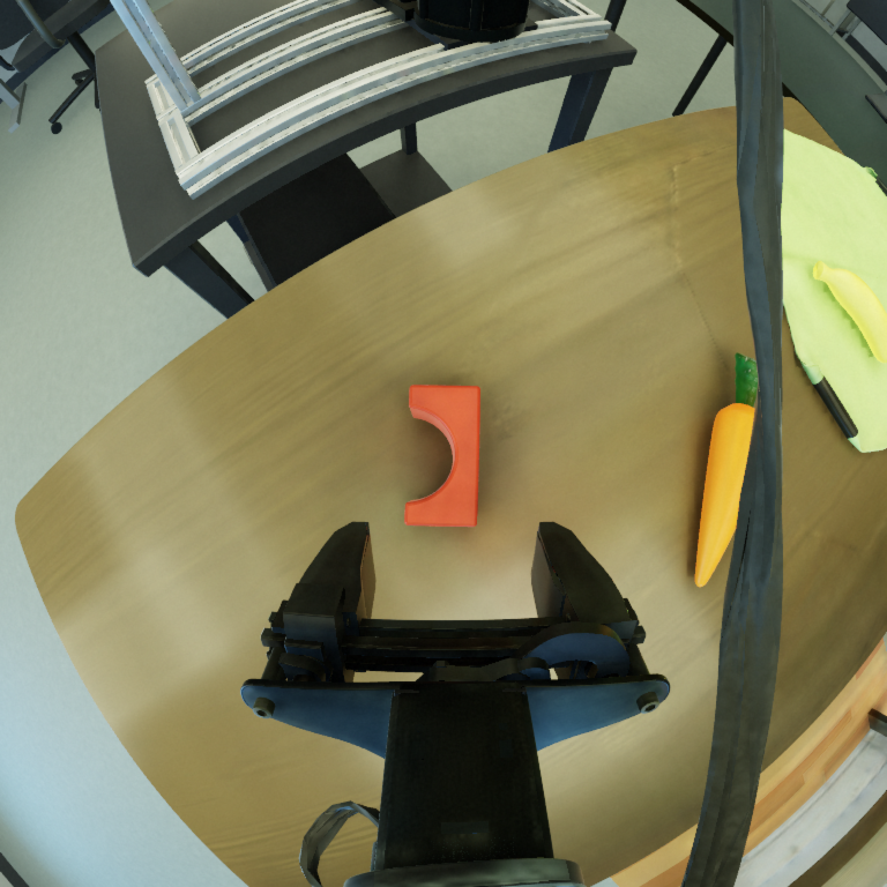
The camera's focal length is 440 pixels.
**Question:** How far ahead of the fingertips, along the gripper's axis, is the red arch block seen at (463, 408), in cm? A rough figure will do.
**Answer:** 5 cm

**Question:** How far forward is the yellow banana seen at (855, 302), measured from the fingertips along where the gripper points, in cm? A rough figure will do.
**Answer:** 10 cm

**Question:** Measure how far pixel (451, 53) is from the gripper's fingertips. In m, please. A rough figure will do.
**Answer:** 0.33 m

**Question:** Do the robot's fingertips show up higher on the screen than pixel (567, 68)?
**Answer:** no

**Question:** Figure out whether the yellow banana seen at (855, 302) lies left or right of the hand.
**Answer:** right

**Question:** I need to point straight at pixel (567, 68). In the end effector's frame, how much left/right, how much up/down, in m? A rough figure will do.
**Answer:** right 0.10 m and up 0.29 m

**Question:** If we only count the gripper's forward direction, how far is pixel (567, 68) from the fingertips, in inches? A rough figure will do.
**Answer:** 9 in

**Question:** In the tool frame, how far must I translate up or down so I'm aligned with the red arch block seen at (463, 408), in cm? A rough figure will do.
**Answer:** up 4 cm

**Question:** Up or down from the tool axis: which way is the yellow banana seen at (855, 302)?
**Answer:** up

